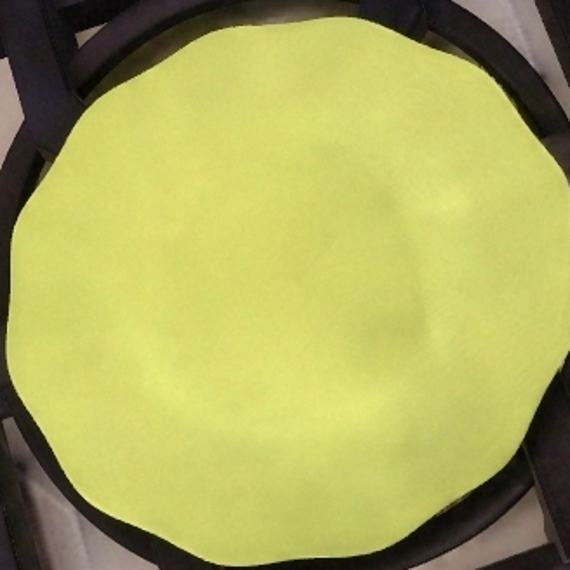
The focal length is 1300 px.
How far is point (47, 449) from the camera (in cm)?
22.4
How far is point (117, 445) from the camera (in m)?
0.212
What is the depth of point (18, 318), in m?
0.216
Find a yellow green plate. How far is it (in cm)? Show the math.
Pixel: (353, 372)
Edge pixels: (265, 24), (316, 557)
Size in pixels = sqrt((316 - 265)^2 + (557 - 24)^2) = 535 px
Real size: about 9.3 cm
Distance = focal length * real size / size in pixels = 1300 * 9.3 / 535 = 22.6 cm
